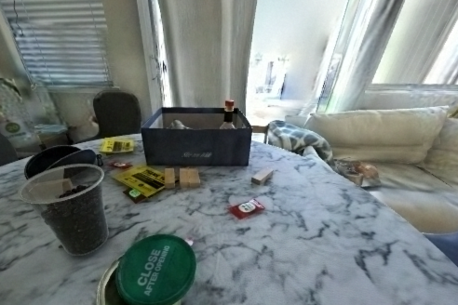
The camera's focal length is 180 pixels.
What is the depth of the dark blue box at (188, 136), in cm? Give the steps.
Real size ≈ 30.2 cm
Edge pixels: (141, 136), (251, 136)
Size in the image = 251 − 141 = 110 px
Depth = focal length × real size / size in the image = 180 × 30.2 / 110 = 49.4 cm
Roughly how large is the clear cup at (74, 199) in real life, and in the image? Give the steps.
Real size ≈ 14.1 cm
Edge pixels: (48, 169), (107, 237)
Size in the image = √((107 − 48)² + (237 − 169)²) = 90 px
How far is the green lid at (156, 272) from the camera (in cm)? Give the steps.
Real size ≈ 8.5 cm
Edge pixels: (116, 272), (196, 272)
Size in the image = 196 − 116 = 80 px
Depth = focal length × real size / size in the image = 180 × 8.5 / 80 = 19.1 cm
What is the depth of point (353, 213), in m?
0.378
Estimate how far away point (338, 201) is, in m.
0.411
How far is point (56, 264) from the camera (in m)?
0.280
